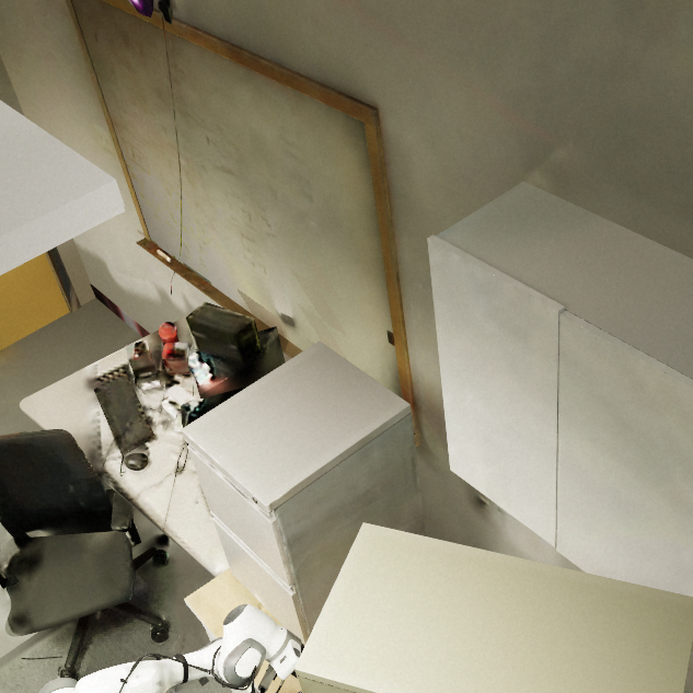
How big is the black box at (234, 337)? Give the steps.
True span ≈ 27.7 cm
Opposite edges: (187, 321), (261, 346)
Apparent span = sqrt((261 - 187)^2 + (346 - 321)^2) = 78 px
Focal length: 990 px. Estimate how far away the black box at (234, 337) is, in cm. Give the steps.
Depth = focal length * true span / apparent span = 990 * 27.7 / 78 = 351.6 cm
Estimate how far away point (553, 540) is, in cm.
243.3
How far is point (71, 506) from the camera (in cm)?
374.2
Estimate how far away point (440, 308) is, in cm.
225.6
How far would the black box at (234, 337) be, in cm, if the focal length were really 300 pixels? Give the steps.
Depth = focal length * true span / apparent span = 300 * 27.7 / 78 = 106.5 cm
